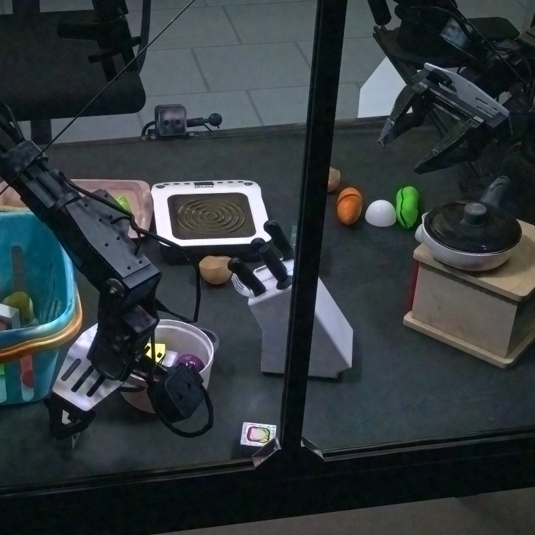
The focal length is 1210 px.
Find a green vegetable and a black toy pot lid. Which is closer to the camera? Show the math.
Green vegetable: pixel (406, 209), depth ≈ 169.0 cm
Black toy pot lid: pixel (454, 218), depth ≈ 144.6 cm
Depths: 144.6 < 169.0
Closer to the camera: black toy pot lid
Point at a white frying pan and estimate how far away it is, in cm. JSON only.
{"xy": [479, 261], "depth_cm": 140.6}
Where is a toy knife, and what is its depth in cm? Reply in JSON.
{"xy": [273, 231], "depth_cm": 138.5}
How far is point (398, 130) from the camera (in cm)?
151.1
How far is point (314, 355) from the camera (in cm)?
141.8
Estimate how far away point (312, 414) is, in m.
1.39
